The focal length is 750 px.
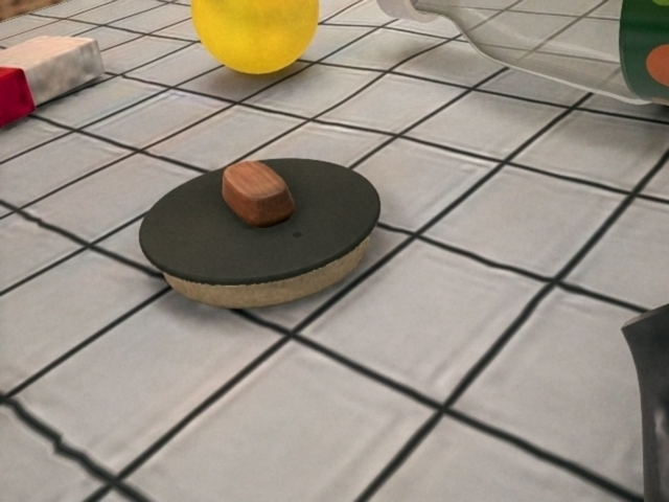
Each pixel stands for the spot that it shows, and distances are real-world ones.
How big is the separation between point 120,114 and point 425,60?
122mm

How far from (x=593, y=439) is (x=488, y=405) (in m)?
0.019

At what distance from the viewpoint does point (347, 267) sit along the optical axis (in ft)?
0.573

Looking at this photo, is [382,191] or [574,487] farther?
[382,191]

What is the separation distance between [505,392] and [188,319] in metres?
0.072

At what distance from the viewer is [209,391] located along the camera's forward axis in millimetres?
148

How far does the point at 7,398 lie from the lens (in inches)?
6.04

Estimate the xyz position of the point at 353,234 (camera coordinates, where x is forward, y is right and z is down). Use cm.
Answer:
(17.1, 0.4, -0.4)

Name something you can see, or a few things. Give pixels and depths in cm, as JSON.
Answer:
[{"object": "black lid", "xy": [199, 247], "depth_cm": 17.2}]

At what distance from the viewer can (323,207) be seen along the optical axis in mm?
181

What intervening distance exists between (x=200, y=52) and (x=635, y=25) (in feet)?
0.665

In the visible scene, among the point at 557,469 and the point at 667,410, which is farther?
the point at 557,469

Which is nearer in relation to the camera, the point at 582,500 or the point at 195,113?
the point at 582,500

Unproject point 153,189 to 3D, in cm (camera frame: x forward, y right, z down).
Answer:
(23.1, -5.6, -1.9)

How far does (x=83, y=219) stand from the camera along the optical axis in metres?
0.219

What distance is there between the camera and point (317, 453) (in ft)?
0.436

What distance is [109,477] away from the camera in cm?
13.2

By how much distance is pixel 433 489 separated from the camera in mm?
124
